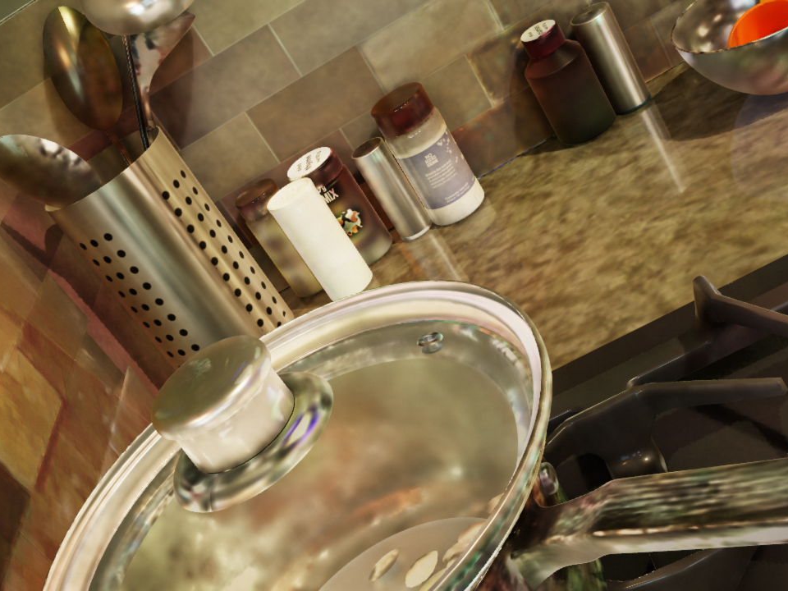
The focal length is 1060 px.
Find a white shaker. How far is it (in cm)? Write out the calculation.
Pixel: (304, 223)
Endpoints: (299, 254), (341, 226)
Size in the image = √((341 − 299)² + (254 − 226)²) = 50 px
Physical size ≈ 3.7 cm
Depth = focal length × physical size ÷ size in the image = 1060 × 3.7 ÷ 50 = 78.4 cm
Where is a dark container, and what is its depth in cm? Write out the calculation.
Pixel: (565, 75)
Endpoints: (549, 54), (594, 138)
Size in the image = √((594 − 549)² + (138 − 54)²) = 95 px
Physical size ≈ 7.2 cm
Depth = focal length × physical size ÷ size in the image = 1060 × 7.2 ÷ 95 = 80.3 cm
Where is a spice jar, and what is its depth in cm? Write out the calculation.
Pixel: (433, 157)
Endpoints: (411, 185), (462, 154)
Size in the image = √((462 − 411)² + (185 − 154)²) = 60 px
Physical size ≈ 4.5 cm
Depth = focal length × physical size ÷ size in the image = 1060 × 4.5 ÷ 60 = 79.5 cm
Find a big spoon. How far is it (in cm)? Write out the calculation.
Pixel: (99, 103)
Endpoints: (58, 7), (111, 141)
Size in the image = √((111 − 58)² + (141 − 7)²) = 144 px
Physical size ≈ 10.1 cm
Depth = focal length × physical size ÷ size in the image = 1060 × 10.1 ÷ 144 = 74.3 cm
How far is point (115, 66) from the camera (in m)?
0.783
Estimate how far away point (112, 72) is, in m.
0.781
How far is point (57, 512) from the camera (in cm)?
61.9
